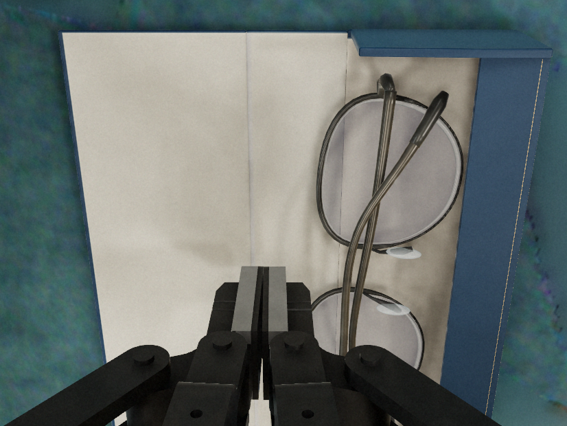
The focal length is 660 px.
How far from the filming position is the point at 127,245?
22.0 cm

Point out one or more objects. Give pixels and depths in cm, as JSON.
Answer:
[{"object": "eyeglasses", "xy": [395, 198], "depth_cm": 21.1}]

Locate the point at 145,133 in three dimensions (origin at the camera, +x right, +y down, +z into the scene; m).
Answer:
(-0.043, -0.025, 0.204)

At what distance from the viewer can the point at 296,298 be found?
18.9cm

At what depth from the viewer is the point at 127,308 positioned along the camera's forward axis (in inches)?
9.08

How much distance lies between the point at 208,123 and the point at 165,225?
3.8 cm

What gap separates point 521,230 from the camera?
186 mm

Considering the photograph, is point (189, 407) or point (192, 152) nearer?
point (189, 407)

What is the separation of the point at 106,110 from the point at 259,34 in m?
0.052

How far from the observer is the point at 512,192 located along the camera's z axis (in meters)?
0.181

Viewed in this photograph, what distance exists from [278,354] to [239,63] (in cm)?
8.8

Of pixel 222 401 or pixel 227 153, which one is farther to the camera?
pixel 227 153

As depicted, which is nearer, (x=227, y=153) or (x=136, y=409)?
(x=136, y=409)

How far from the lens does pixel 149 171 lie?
0.687 feet

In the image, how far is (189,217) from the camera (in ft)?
0.709

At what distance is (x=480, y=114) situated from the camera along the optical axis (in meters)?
0.173

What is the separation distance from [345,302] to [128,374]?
0.076 meters

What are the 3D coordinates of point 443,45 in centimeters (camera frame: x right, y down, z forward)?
(4.1, -4.3, 16.8)
